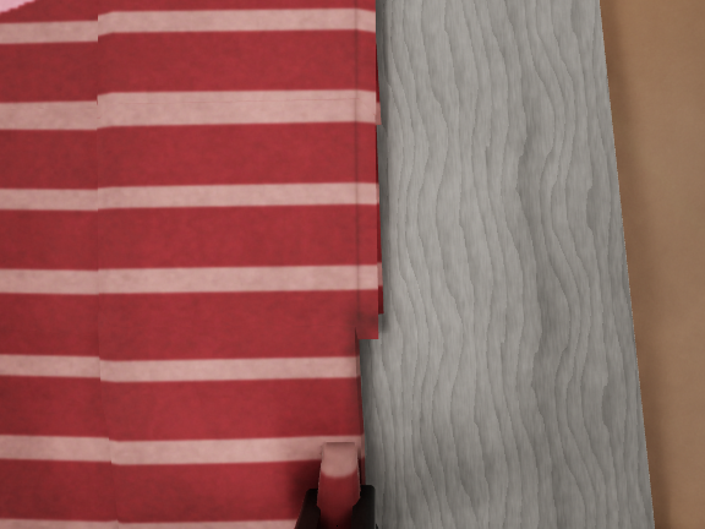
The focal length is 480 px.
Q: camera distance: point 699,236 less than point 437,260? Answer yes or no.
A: No
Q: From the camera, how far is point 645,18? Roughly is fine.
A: The depth is 9 in.
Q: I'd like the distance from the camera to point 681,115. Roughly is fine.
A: I'd say 9 in.
